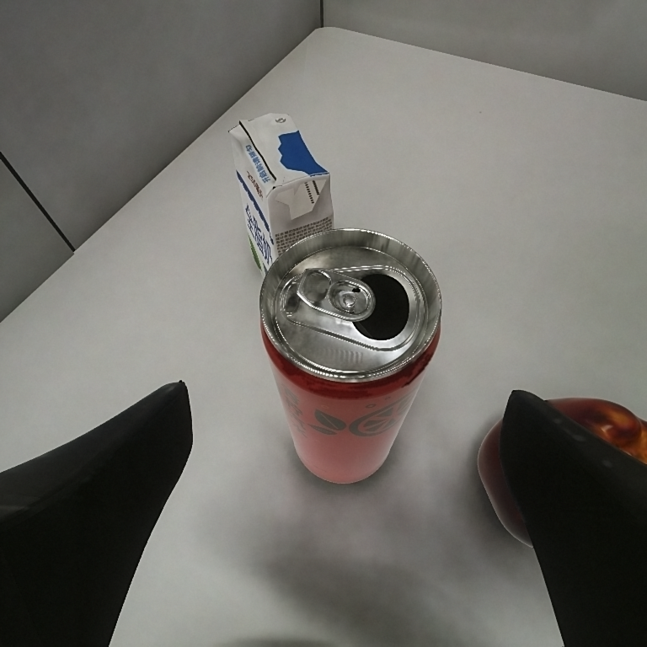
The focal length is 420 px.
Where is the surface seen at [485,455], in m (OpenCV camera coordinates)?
(0.082, 0.066, 0.210)

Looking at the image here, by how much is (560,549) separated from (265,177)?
0.194 metres

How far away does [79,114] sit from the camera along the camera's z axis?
287mm

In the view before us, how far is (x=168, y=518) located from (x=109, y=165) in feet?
0.856

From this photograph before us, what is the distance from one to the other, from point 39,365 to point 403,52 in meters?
0.471

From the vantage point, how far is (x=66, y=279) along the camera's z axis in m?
0.314

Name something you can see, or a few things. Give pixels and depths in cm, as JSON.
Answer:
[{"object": "red soda can", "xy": [372, 332], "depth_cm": 18.8}]

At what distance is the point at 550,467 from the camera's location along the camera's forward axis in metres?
0.093

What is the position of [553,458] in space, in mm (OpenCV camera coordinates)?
(51, 30, 92)

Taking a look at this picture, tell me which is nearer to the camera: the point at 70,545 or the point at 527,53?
the point at 70,545

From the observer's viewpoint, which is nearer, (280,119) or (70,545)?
(70,545)

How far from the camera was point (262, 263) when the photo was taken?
0.283 m

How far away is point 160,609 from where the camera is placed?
207 millimetres

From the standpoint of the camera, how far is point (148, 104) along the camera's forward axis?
1.092ft

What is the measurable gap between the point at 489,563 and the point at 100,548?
200 mm

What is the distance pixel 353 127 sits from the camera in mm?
400

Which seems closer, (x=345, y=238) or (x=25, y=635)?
(x=25, y=635)

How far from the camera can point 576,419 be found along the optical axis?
176 mm
